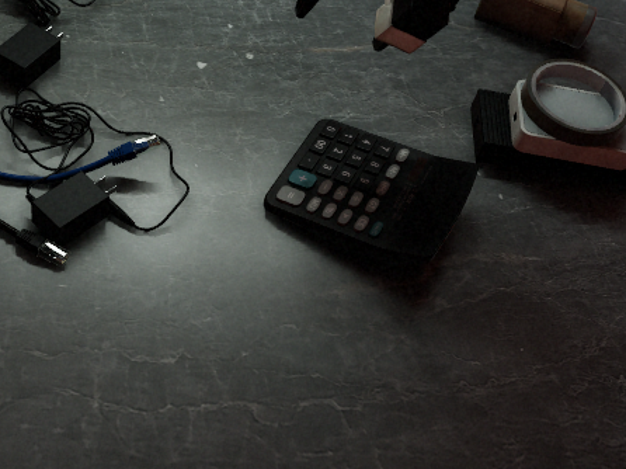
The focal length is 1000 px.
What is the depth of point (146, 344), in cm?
72.3
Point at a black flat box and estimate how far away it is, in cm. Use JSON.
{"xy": [490, 111], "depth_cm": 89.6}
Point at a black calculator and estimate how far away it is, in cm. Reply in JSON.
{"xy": [378, 186], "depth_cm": 81.8}
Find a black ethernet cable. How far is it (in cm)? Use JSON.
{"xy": [62, 254], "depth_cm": 75.1}
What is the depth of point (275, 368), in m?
0.723
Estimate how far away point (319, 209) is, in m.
0.804
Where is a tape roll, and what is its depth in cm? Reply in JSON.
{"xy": [549, 118], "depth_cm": 84.2}
